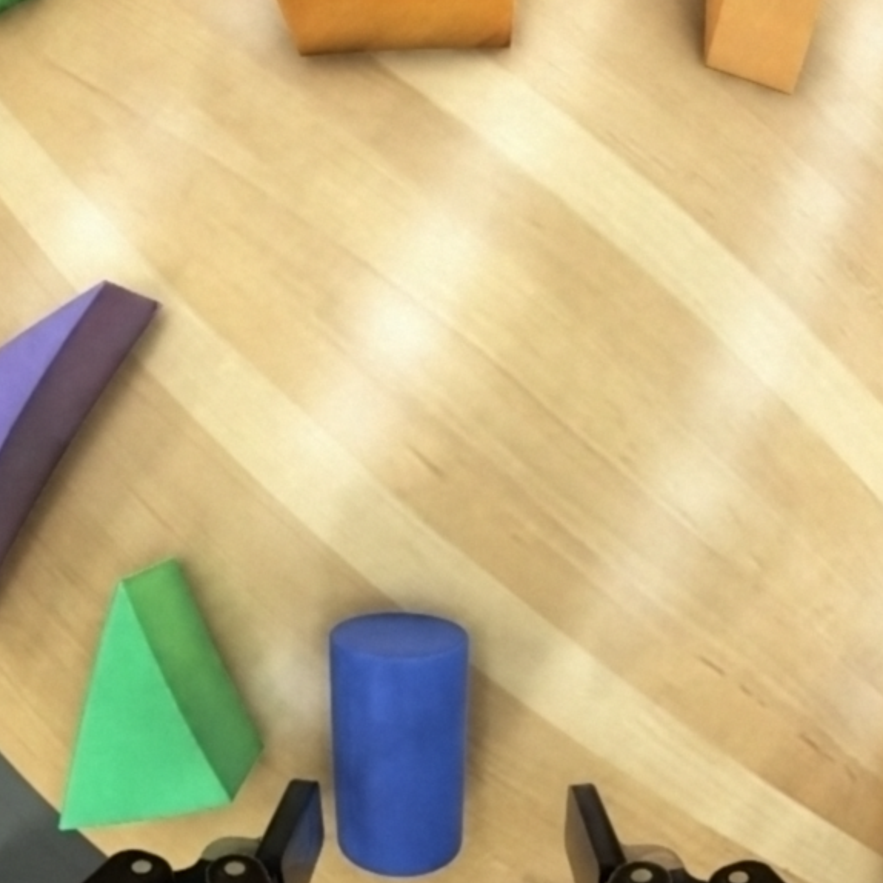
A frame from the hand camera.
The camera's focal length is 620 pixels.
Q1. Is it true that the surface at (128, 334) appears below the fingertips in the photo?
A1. No.

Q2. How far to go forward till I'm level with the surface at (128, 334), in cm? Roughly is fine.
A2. Approximately 3 centimetres.

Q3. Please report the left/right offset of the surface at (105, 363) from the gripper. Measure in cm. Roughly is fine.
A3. 11 centimetres left.

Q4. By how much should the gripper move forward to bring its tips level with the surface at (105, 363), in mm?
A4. Close to 30 millimetres.

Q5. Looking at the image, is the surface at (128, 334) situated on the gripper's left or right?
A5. Looks like left.

